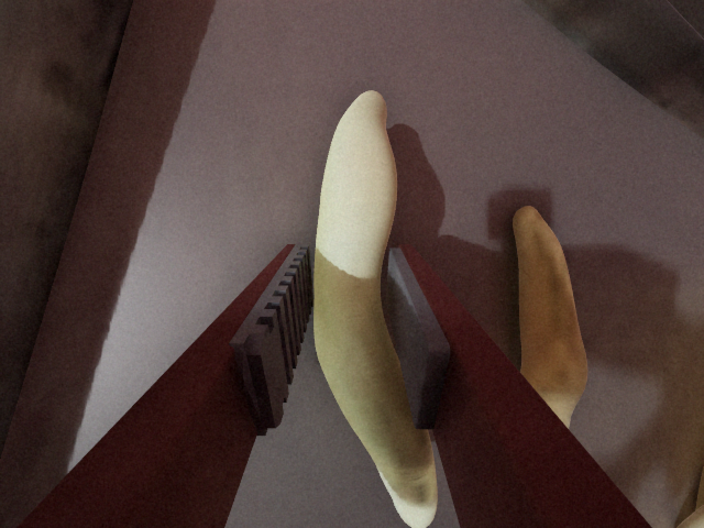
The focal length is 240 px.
Check if the slender curved strip at <547, 300> is closer to camera than the curved cream strip at <352, 252>. Return JSON.
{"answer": false}
camera to the spot at <366, 420> distance pls
In mm, please. Return JSON.
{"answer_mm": 65}
Determine the distance from the spot at <366, 420> to the spot at <341, 369>. In mm, please. Return JSON.
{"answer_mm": 15}
closer to camera: the spot at <681, 272> or the spot at <581, 80>? Return JSON.
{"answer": "spot at <581, 80>"}
Need the farther of the spot at <341, 369> and the spot at <201, 248> from the camera. Return JSON.
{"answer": "spot at <201, 248>"}
Distance from the slender curved strip at <547, 300> to the spot at <681, 272> in mm? Return JSON.
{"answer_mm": 178}
Measure the straight-line distance from the spot at <581, 80> to the curved cream strip at <352, 252>. In mm, please. Return JSON.
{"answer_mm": 210}
Let me know the depth of the spot at <150, 355>. In mm, please. Return JSON.
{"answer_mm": 82}
